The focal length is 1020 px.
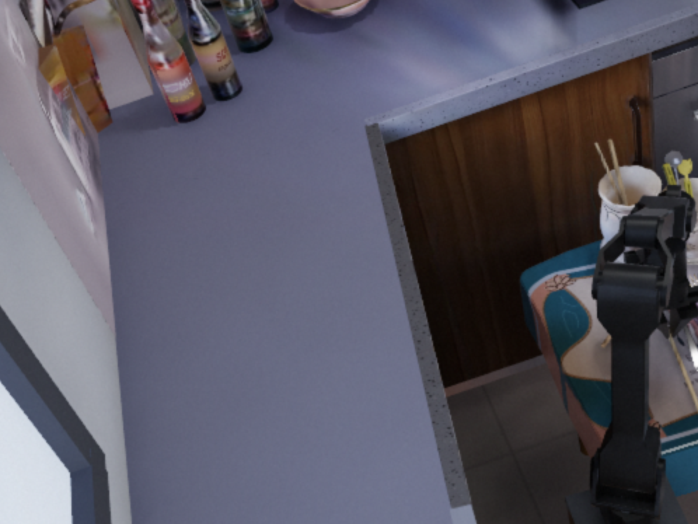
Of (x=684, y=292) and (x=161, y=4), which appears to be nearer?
(x=684, y=292)

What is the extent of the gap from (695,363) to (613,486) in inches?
12.02

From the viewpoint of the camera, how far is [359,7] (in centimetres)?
183.1

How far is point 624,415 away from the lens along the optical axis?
126.0 cm

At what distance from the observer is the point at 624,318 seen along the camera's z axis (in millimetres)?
1186

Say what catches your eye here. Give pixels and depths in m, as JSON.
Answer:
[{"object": "red bottle", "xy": [173, 87], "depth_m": 1.689}, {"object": "oil bottle", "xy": [252, 37], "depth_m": 1.822}, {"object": "soy sauce bottle", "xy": [224, 86], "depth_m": 1.739}]

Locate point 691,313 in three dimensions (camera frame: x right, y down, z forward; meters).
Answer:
(0.500, 0.074, 1.510)

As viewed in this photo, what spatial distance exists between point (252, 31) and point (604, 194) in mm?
681

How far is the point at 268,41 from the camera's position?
1.846 meters

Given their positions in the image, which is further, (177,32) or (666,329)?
(177,32)

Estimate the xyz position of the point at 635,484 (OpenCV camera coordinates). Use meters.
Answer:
(0.356, 0.276, 1.291)

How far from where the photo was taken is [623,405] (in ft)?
4.114

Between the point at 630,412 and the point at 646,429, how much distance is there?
4.9 cm

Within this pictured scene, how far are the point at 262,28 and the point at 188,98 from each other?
21.6cm

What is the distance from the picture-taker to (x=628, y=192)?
1.662m

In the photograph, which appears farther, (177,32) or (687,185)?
(177,32)

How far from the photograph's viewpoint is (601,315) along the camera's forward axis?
1.196 meters

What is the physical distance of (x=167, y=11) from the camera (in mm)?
1782
